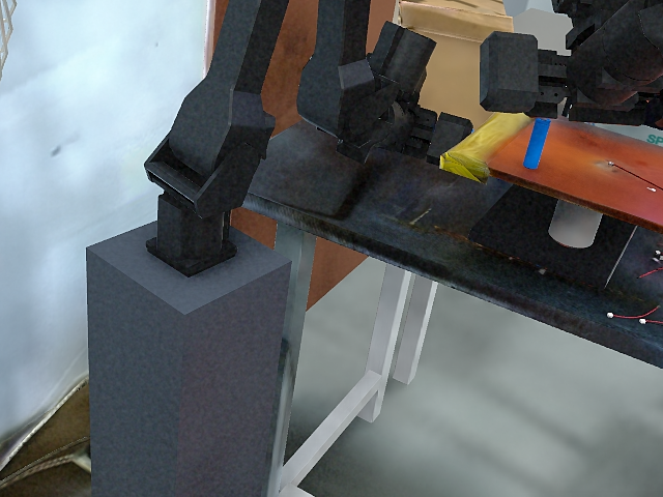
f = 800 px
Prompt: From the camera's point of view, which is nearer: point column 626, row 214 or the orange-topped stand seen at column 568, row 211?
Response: point column 626, row 214

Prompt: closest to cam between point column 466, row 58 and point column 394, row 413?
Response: point column 466, row 58

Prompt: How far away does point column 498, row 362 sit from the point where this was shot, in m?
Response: 1.918

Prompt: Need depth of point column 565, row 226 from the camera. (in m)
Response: 0.851

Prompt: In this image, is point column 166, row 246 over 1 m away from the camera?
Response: No

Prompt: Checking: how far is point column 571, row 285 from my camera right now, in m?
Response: 0.824

